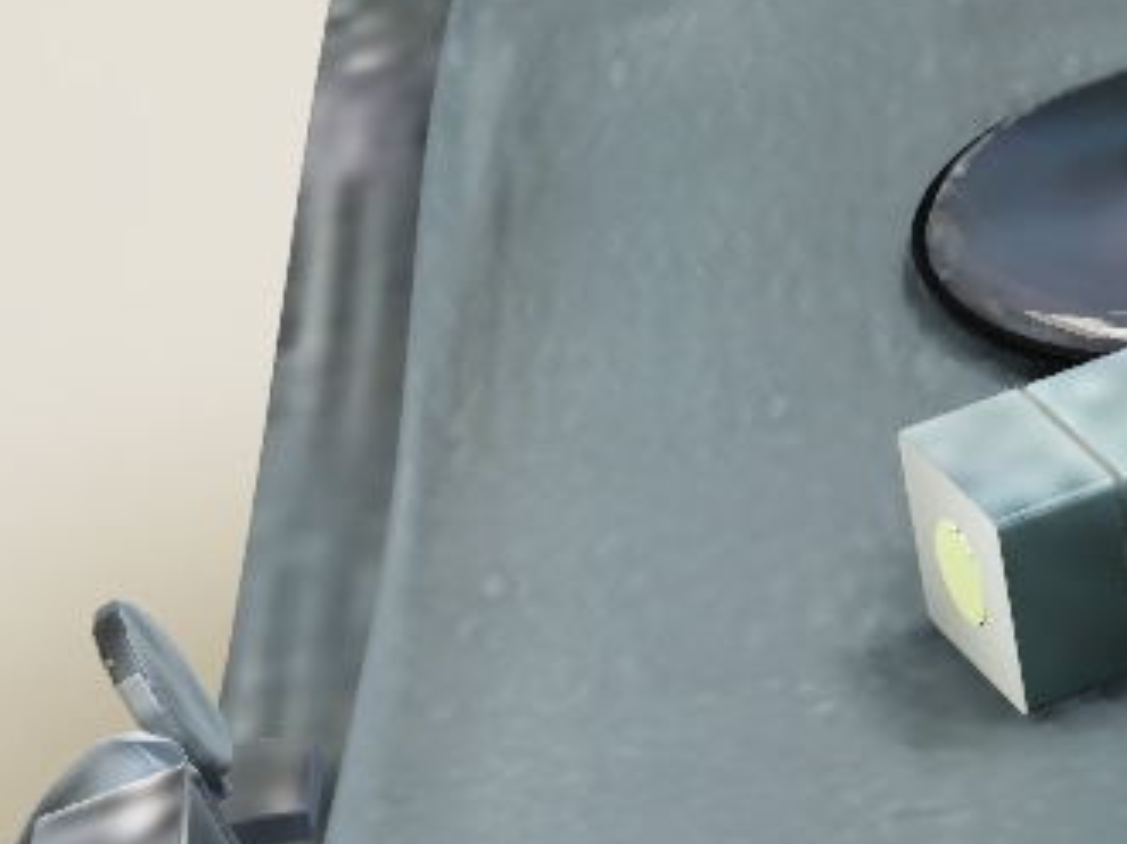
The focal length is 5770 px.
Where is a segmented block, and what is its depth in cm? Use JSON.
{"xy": [1043, 497], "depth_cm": 91.9}
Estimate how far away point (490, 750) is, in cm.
95.2
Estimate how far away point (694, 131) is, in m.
1.132
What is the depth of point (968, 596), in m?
0.938
